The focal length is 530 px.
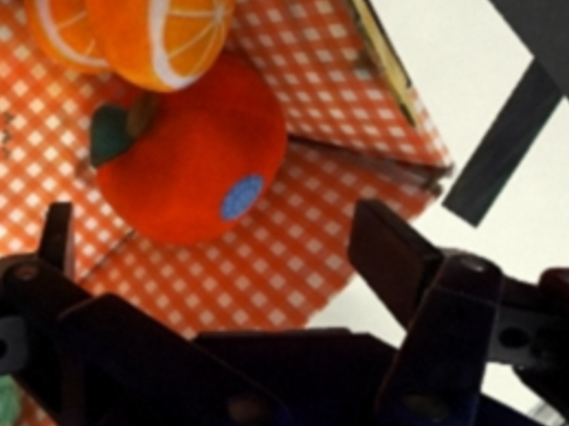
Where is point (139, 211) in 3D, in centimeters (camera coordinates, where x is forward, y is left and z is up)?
(19.2, 5.6, 0.0)

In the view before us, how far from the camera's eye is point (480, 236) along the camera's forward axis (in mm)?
454

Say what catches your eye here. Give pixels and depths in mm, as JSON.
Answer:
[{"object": "red fruit", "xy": [236, 146], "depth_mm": 190}]

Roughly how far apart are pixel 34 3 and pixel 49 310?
126mm

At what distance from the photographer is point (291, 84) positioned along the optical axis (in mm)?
229

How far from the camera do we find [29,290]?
3.86 inches

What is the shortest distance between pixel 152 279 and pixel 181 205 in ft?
0.228

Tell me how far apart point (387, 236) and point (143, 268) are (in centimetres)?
13.4

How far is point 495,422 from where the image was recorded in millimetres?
96

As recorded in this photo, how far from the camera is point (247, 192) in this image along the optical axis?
20.4 cm

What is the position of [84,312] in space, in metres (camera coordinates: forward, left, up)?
(0.089, 0.036, -0.018)

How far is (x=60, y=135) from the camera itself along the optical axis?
8.74 inches

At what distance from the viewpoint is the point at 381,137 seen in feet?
0.770

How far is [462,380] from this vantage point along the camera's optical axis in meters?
0.092
